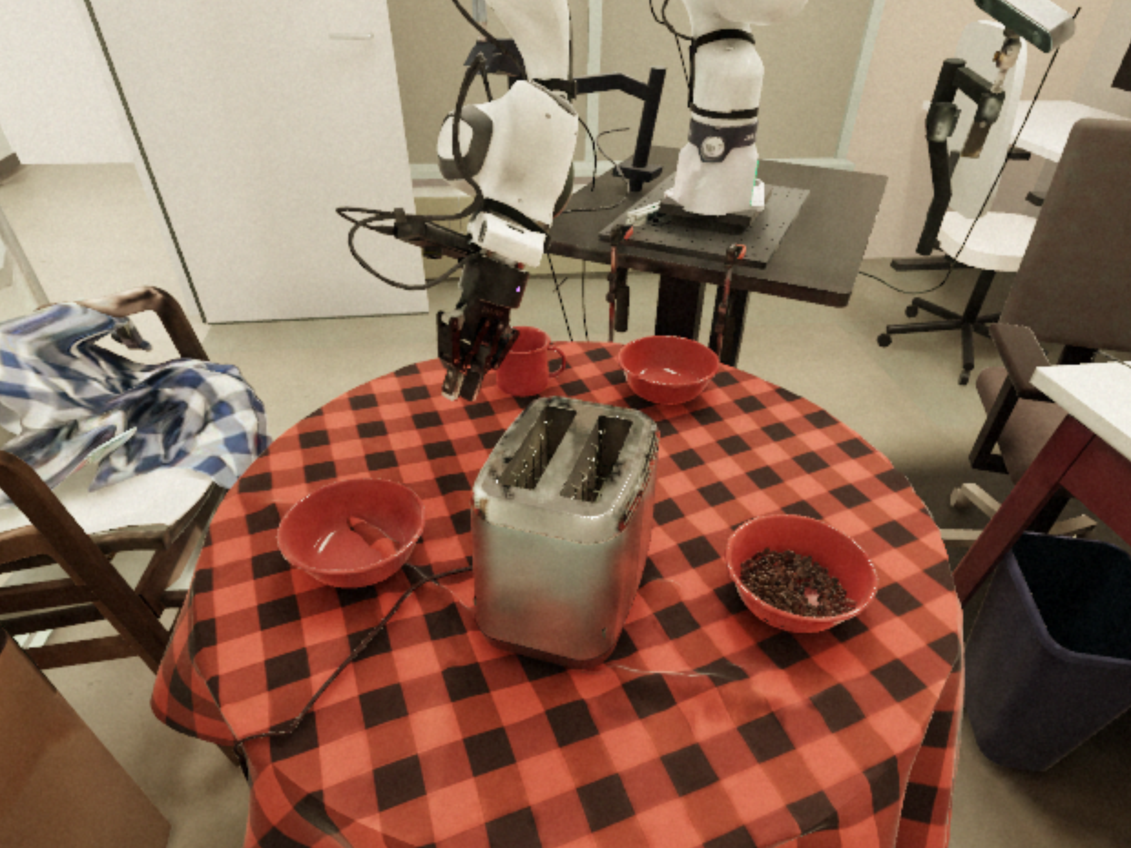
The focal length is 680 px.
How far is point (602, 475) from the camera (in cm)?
75.7
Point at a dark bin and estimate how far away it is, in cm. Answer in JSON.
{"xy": [1037, 651], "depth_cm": 121.7}
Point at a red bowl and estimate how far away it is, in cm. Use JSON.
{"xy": [311, 548], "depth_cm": 79.5}
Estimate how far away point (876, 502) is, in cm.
90.5
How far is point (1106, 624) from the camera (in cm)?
135.0
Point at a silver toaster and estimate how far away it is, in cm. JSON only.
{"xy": [529, 511], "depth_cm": 59.1}
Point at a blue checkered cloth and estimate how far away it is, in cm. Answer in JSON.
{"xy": [172, 427], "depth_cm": 122.2}
